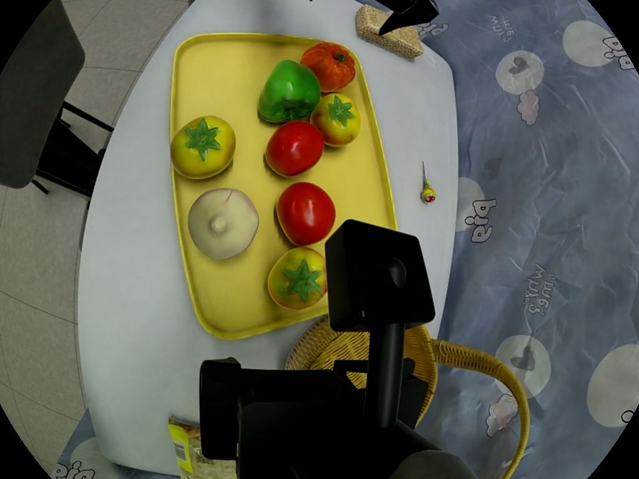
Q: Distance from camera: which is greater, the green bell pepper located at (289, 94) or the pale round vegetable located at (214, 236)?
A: green bell pepper
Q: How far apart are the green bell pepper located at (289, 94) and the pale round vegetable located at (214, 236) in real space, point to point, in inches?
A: 7.2
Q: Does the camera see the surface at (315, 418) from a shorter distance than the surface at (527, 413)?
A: yes
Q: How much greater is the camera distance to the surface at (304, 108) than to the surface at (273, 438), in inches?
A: 7.6
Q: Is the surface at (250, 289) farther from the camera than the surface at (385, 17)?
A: no
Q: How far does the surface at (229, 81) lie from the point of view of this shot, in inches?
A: 11.0
